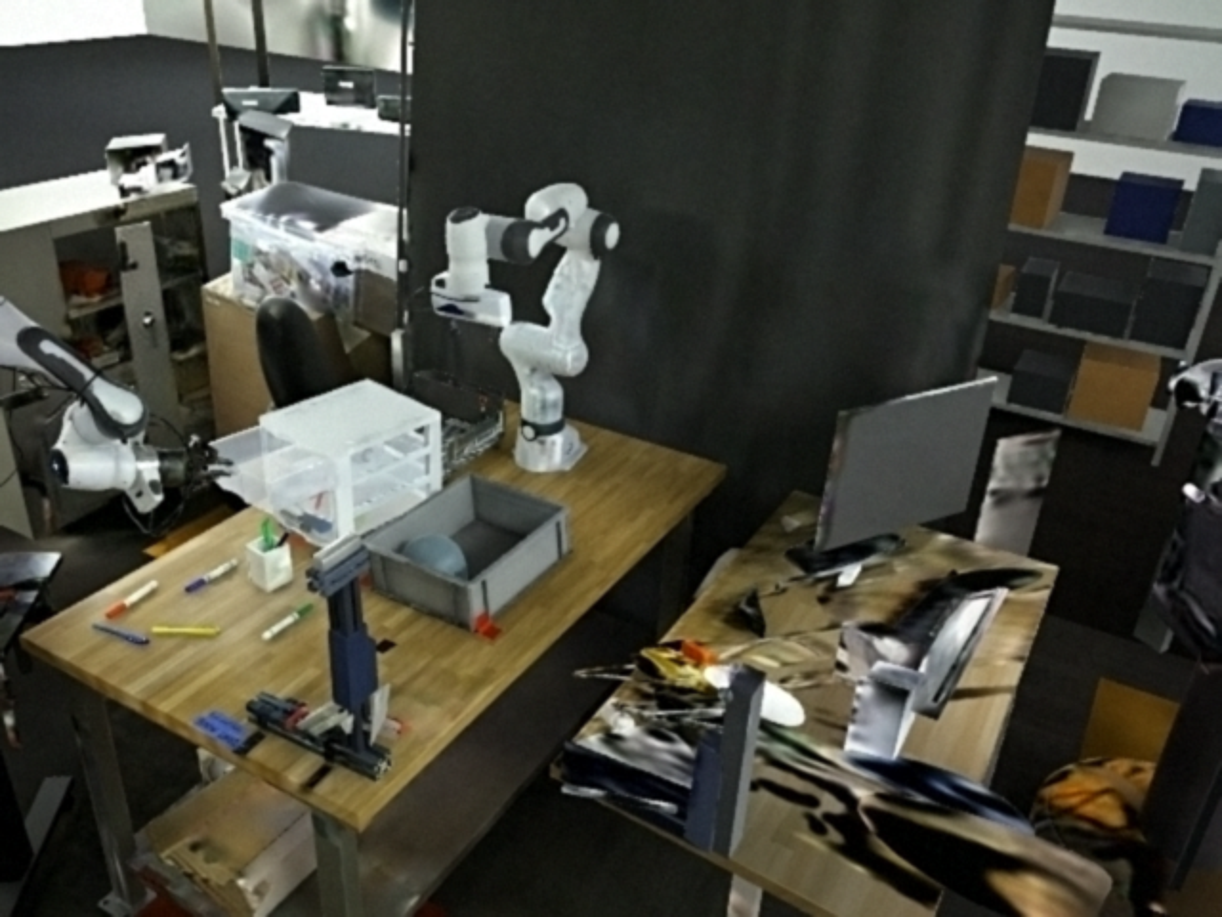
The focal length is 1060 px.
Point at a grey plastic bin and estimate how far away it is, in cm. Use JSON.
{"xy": [491, 516], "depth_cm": 260.4}
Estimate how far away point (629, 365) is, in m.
3.065
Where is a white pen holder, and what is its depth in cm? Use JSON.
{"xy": [266, 560], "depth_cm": 229.8}
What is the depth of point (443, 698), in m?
2.057
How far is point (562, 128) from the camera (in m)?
2.878
